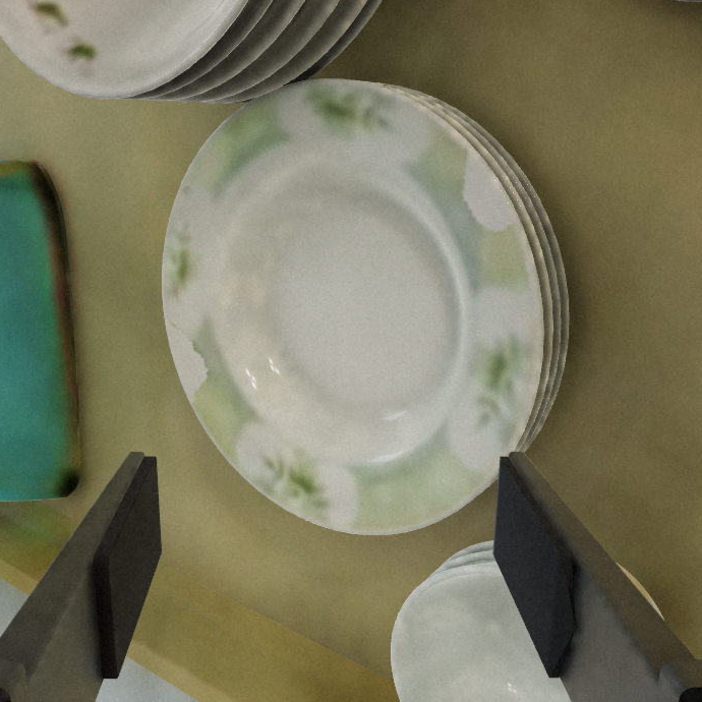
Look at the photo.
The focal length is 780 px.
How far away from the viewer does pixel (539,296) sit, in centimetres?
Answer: roughly 29 cm
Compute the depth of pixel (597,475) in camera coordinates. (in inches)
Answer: roughly 14 in
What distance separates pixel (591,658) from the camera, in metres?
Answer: roughly 0.14 m
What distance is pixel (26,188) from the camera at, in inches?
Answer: roughly 20 in
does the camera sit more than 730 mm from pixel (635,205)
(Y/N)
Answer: N
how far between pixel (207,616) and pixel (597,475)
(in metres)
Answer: roughly 0.30 m
